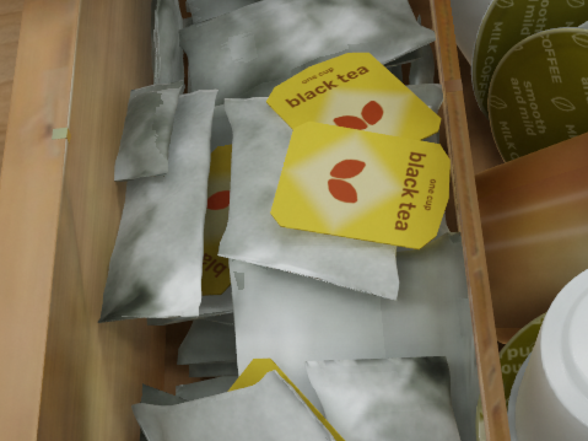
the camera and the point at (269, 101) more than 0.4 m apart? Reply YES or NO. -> NO
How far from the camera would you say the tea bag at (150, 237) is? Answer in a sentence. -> The tea bag at (150, 237) sits about 0.240 m away.
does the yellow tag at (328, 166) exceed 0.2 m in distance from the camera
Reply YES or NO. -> YES
